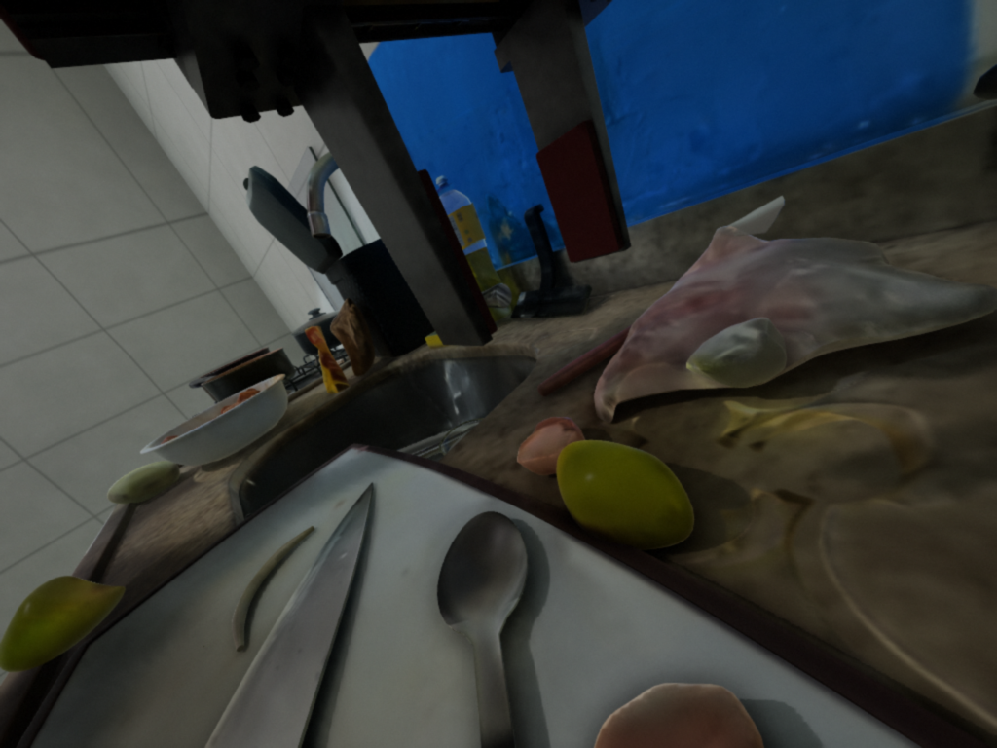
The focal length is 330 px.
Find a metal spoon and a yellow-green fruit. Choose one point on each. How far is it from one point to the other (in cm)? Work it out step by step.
Metal spoon: at (498, 571), depth ~ 13.6 cm
Yellow-green fruit: at (649, 510), depth ~ 12.0 cm
Difference across the image ~ 6.4 cm
Depth difference = 13.6 - 12.0 = 1.6 cm
Total distance = sqrt(difference across the image**2 + depth difference**2) = sqrt(6.4**2 + 1.6**2) = 6.6 cm
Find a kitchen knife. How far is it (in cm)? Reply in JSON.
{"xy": [253, 710], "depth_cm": 12.4}
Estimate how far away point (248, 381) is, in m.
0.713
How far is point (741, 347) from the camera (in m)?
0.156
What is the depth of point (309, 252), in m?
0.589
